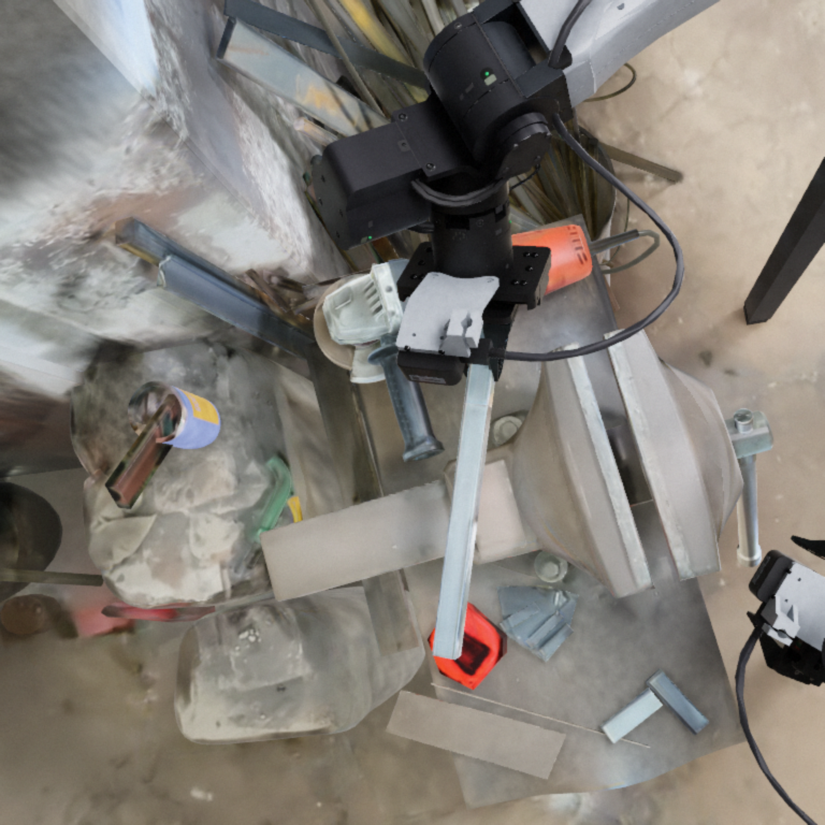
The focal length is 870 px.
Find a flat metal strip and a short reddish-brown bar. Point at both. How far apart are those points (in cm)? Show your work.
Flat metal strip: pixel (511, 751), depth: about 84.4 cm
Short reddish-brown bar: pixel (138, 456), depth: about 102.2 cm
Difference in the image plane: about 50.0 cm
Depth difference = 102.2 - 84.4 = 17.8 cm
Total distance = sqrt(difference in the image plane^2 + depth difference^2) = sqrt(50.0^2 + 17.8^2) = 53.1 cm
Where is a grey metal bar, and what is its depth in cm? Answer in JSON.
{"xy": [465, 546], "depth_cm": 67.1}
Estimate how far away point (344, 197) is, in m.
0.524
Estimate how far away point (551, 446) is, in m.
0.718
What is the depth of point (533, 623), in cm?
85.4
